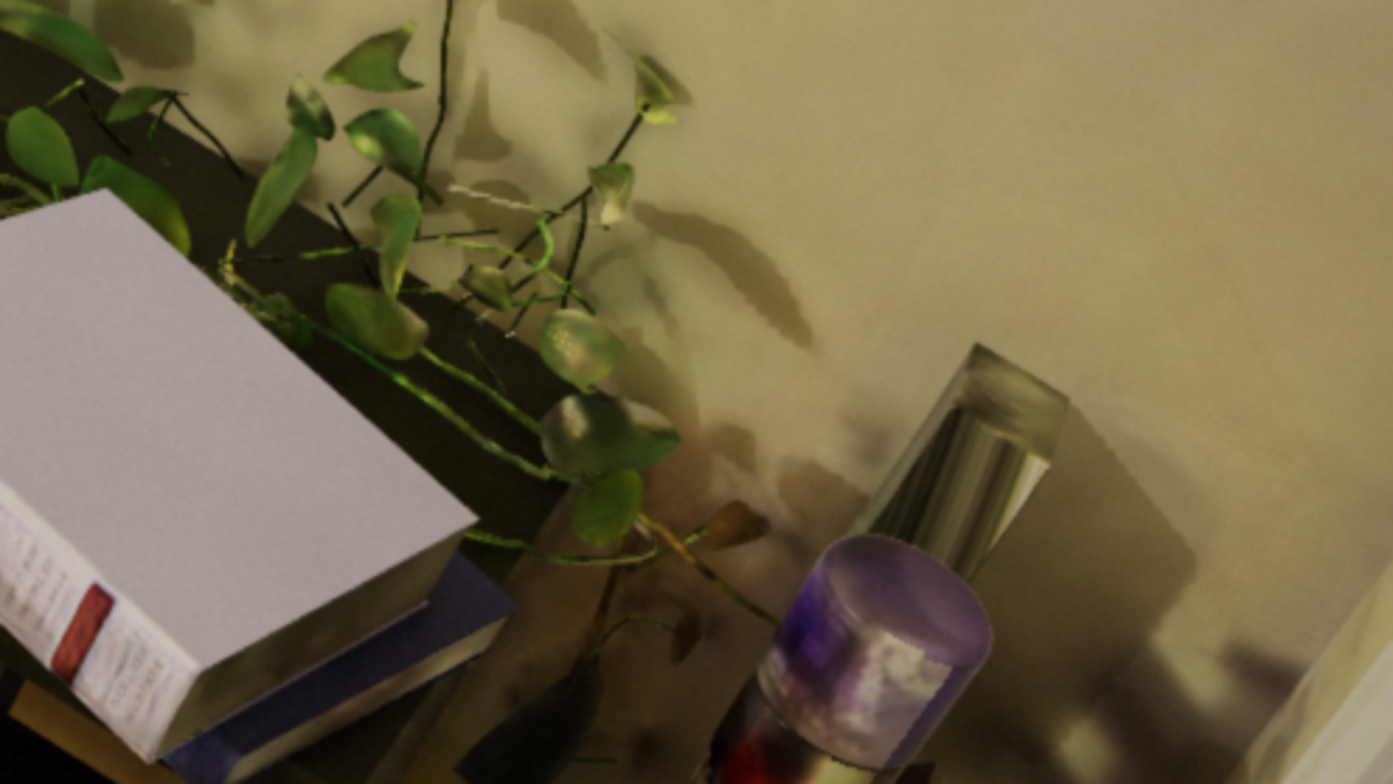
Looking at the thick white book at <200, 535> and the green trailing plant at <582, 428>, what sits nearer the lens is the thick white book.
The small purple jar measures 8cm across.
By my estimate, the blue book at <476, 613> is 156cm from the camera.
